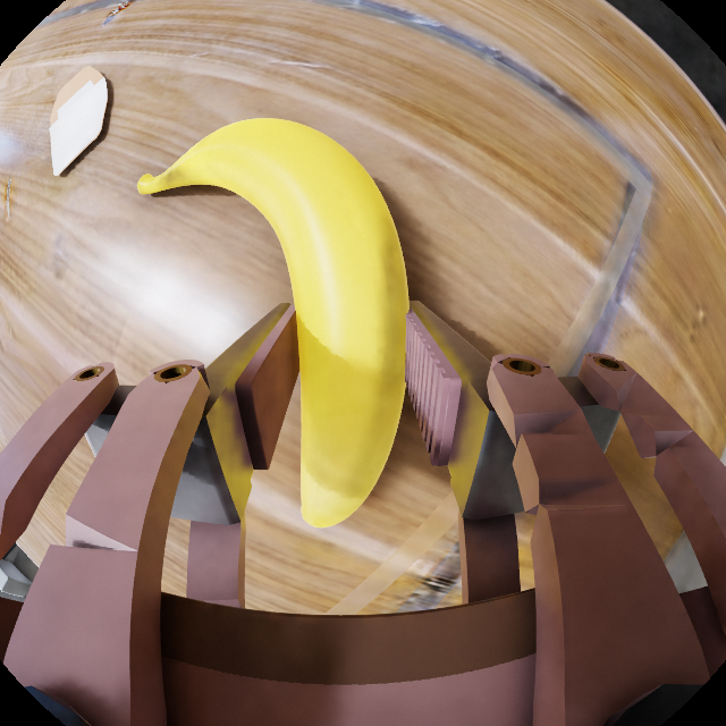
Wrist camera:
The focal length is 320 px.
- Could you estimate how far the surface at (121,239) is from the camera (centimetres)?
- Roughly 11.7 cm
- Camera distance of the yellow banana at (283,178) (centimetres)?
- Roughly 8.0 cm
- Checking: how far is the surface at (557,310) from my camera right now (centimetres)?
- Roughly 12.8 cm
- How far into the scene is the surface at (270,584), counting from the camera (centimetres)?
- Roughly 13.8 cm
